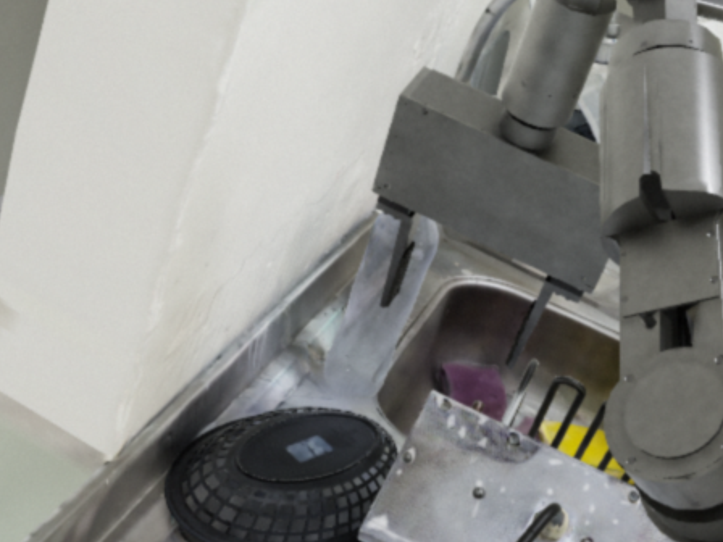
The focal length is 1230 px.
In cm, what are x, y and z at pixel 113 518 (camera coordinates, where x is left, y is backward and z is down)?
(17.6, -89.6, 17.6)

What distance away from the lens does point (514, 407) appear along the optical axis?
109.2cm

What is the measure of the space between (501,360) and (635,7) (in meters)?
0.845

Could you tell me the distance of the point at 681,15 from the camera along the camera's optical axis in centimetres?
63.6

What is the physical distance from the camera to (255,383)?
1099 millimetres

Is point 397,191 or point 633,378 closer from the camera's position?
point 633,378

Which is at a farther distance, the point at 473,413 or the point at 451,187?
the point at 473,413

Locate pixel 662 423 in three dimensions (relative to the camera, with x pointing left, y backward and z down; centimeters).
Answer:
(-12.5, -50.9, 6.4)

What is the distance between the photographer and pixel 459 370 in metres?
1.469

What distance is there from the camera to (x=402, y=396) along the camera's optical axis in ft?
4.460

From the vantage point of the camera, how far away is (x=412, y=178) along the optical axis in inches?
32.17

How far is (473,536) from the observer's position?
910 mm

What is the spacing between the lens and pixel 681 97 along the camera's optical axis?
1.906 ft

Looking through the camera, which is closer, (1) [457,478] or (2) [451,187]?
(2) [451,187]

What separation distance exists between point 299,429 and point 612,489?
0.253m

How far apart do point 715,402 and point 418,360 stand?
0.894 m

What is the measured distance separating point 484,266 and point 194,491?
24.62 inches
